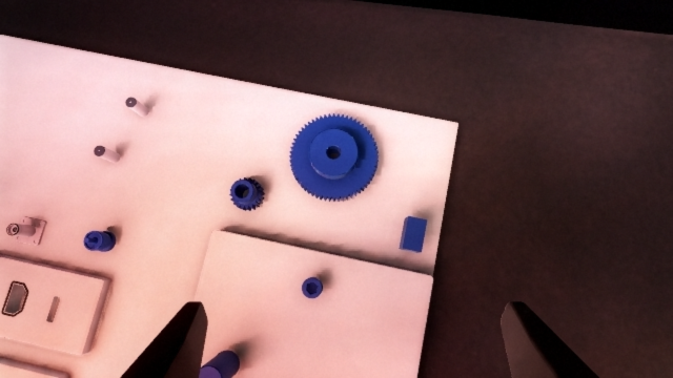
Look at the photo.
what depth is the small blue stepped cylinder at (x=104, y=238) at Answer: That's 0.267 m.
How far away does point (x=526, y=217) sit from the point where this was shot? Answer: Its depth is about 0.284 m.
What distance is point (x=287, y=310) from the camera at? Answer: Point (x=287, y=310) sits about 0.257 m away.
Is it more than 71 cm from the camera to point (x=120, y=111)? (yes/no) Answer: no
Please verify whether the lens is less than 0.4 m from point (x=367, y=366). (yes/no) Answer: yes
